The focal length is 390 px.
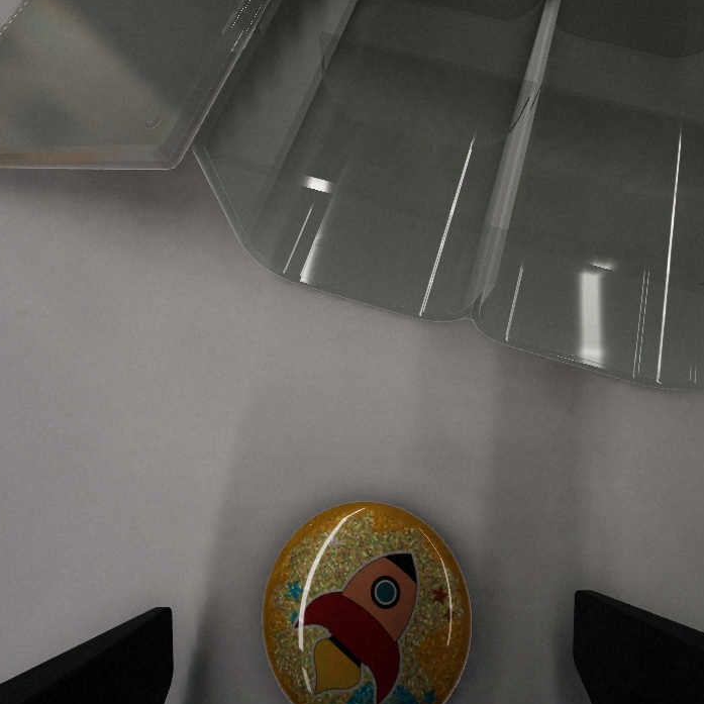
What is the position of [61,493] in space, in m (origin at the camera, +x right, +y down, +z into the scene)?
(-0.069, 0.034, 0.094)

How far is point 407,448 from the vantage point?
0.097 m

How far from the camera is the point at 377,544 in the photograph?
0.084 m

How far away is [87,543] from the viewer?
9.1 centimetres

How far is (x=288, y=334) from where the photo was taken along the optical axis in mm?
105

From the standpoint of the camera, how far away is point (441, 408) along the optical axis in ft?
0.327

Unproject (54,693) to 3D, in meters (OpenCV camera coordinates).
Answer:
(-0.034, 0.039, 0.045)

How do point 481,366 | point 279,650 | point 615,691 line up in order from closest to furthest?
1. point 615,691
2. point 279,650
3. point 481,366

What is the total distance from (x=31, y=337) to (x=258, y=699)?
0.104 metres

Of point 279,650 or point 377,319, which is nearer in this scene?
point 279,650

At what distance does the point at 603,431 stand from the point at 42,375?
0.476 feet

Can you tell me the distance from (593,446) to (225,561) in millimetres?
93

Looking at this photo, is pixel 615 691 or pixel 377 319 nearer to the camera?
pixel 615 691

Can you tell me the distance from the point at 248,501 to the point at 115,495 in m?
0.032

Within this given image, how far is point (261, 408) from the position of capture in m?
0.100

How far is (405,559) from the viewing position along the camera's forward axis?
0.273 feet

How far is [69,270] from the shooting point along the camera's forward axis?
11.1cm
